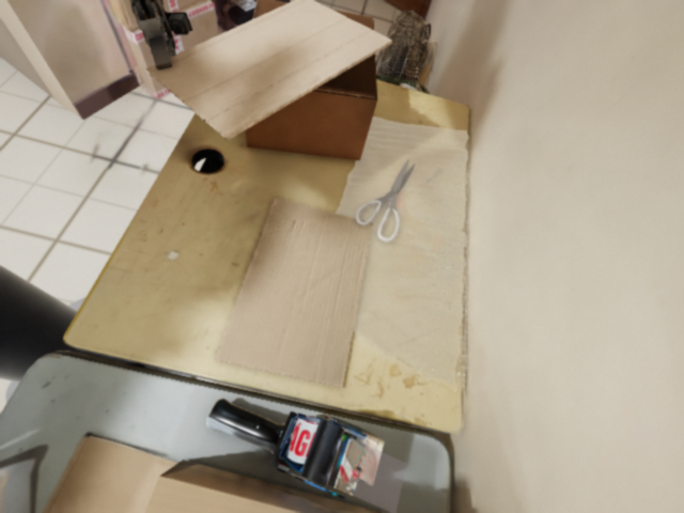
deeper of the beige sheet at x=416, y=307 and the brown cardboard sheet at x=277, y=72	beige sheet
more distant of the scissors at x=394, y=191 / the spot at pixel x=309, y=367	scissors at x=394, y=191
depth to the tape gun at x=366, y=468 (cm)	38
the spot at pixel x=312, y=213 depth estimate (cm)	64
